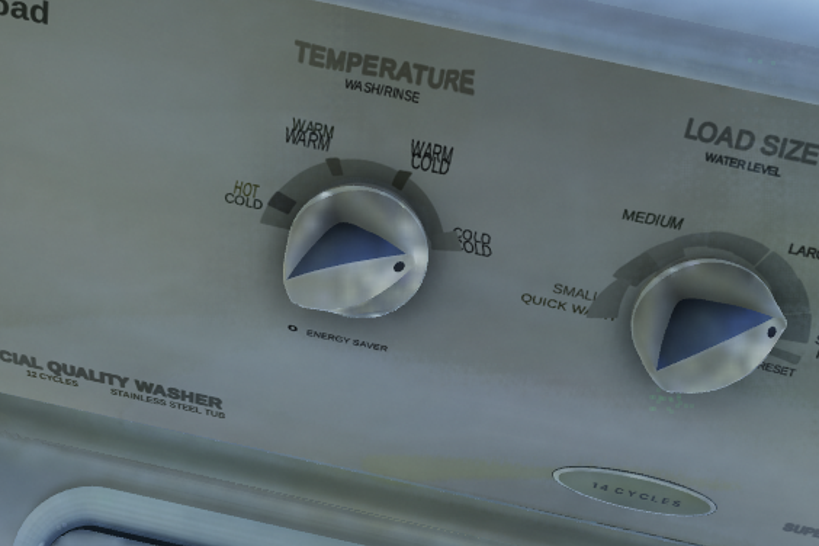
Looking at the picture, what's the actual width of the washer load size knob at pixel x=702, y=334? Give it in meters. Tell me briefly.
Just about 0.038 meters.
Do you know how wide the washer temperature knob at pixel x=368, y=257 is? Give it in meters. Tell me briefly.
About 0.038 meters across.
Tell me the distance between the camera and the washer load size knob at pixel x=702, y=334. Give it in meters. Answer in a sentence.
I'd estimate 0.225 meters.
